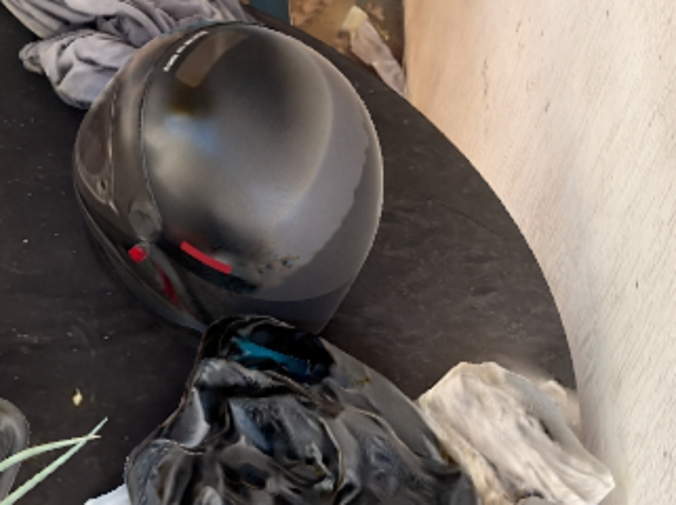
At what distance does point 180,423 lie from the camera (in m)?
2.007

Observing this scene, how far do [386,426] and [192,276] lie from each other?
0.206m

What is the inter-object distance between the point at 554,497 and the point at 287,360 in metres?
0.257

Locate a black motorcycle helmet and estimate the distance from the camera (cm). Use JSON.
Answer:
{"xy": [285, 198], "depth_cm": 201.6}

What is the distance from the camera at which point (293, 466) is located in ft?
6.630

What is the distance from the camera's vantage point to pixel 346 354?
2.086 meters

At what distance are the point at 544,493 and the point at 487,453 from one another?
6.0 cm

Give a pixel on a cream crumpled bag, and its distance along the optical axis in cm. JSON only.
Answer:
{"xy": [502, 428], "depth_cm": 209.9}

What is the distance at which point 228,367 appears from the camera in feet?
6.609

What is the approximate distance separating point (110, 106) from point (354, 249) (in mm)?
240

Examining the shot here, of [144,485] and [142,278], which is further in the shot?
[142,278]

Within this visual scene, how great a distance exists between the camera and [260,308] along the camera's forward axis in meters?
2.082

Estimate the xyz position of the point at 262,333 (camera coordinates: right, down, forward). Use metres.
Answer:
(-0.064, 0.068, 2.076)

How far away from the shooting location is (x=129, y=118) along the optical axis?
206.0 centimetres

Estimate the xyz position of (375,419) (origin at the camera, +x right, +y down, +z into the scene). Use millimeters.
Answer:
(32, 139, 2043)

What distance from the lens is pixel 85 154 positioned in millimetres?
2126

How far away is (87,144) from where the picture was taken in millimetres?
2124
